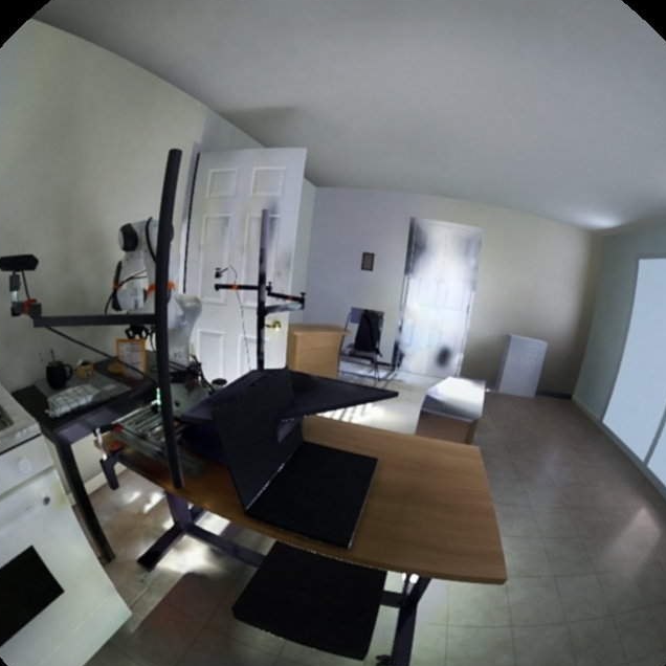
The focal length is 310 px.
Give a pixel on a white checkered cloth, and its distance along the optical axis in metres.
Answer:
(56, 405), 0.813 metres

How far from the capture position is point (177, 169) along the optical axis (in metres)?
0.513

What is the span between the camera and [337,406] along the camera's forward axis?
3.075 ft

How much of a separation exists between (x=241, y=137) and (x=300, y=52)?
126.1 cm

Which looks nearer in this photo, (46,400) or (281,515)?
(281,515)

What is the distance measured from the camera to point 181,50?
3.364 feet

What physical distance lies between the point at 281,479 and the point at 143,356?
35.58 inches

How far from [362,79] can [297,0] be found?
707 mm

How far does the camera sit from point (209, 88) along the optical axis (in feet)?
4.842

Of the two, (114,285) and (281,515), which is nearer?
(281,515)

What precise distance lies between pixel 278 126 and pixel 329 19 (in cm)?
136.1

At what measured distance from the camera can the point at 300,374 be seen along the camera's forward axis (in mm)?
1173

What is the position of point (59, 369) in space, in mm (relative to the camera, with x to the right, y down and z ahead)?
(-1162, 130, 962)

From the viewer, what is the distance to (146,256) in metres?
0.875

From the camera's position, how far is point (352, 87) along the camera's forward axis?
1490 mm

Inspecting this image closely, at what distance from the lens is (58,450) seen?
0.756 meters

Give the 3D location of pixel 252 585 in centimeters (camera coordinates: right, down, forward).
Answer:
(-29.4, 90.1, 83.6)

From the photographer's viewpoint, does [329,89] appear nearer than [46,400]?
No

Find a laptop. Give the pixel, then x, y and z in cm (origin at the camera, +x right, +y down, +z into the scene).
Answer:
[294, 475], at (-10.3, 37.7, 76.4)
